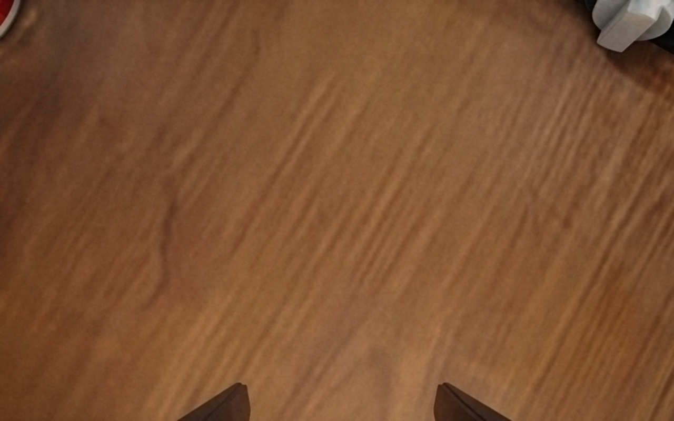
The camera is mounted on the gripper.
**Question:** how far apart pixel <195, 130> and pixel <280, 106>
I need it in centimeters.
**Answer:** Approx. 3.3 cm.

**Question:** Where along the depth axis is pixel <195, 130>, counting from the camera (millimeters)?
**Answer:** Approx. 181 mm.

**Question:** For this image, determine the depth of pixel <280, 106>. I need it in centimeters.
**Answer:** Approx. 18.5 cm.

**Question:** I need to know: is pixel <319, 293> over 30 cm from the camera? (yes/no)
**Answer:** No.

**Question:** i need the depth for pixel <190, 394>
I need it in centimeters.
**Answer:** Approx. 17.7 cm.

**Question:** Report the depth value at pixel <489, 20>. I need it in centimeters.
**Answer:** Approx. 19.5 cm.

